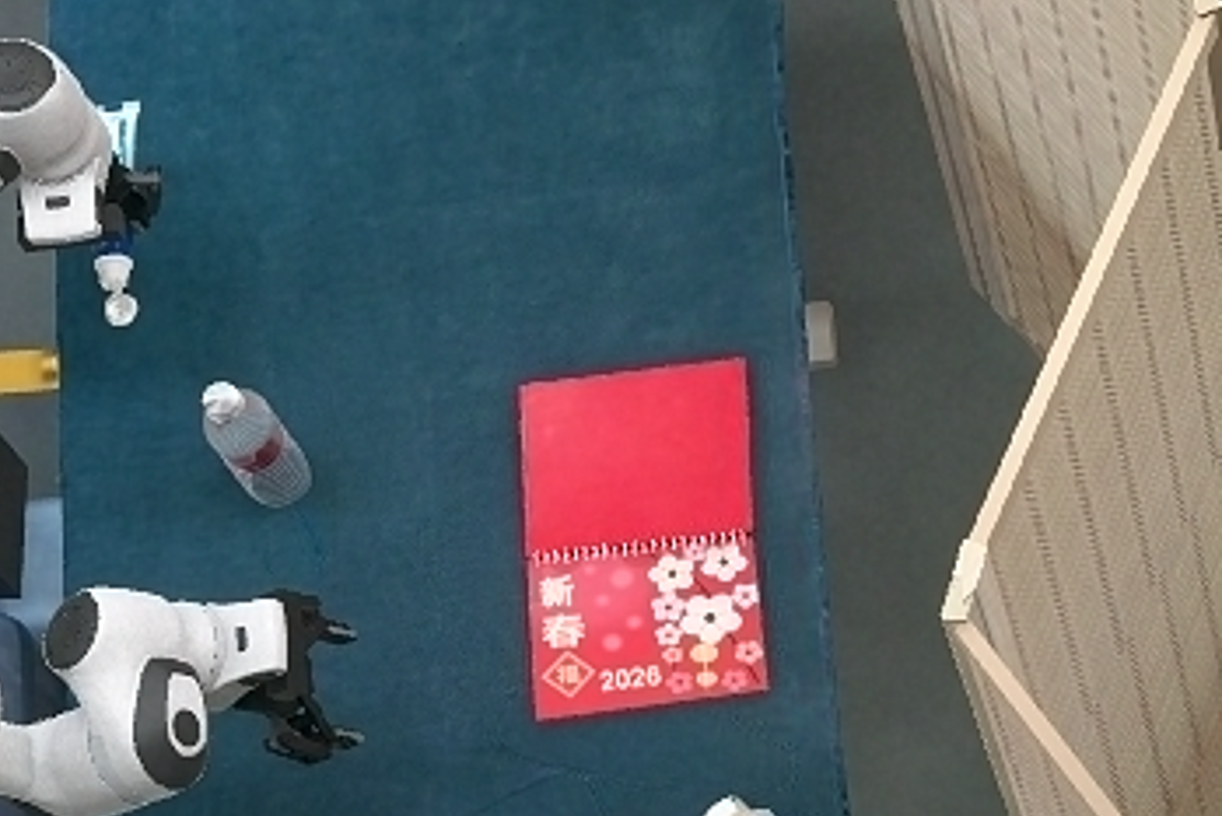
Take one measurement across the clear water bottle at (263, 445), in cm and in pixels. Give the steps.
Physical size ≈ 6.0 cm
Endpoints: (231, 469), (285, 430)
Size in pixels = √((285 - 231)² + (469 - 430)²) = 67 px
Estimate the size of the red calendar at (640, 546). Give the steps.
Physical size ≈ 31.6 cm
Endpoints: (628, 371), (652, 706)
Size in pixels = √((652 - 628)² + (706 - 371)²) = 336 px
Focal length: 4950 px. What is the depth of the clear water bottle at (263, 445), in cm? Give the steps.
Distance = focal length × physical size / size in pixels = 4950 × 6.0 / 67 = 443.3 cm
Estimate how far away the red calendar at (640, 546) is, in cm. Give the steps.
Distance = focal length × physical size / size in pixels = 4950 × 31.6 / 336 = 465.5 cm
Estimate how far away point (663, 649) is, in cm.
444.4
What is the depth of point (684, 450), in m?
4.496
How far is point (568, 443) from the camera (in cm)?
452.2
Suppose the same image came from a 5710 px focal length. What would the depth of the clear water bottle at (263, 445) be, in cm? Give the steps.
Distance = focal length × physical size / size in pixels = 5710 × 6.0 / 67 = 511.3 cm
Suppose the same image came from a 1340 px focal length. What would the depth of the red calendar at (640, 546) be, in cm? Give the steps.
Distance = focal length × physical size / size in pixels = 1340 × 31.6 / 336 = 126.0 cm
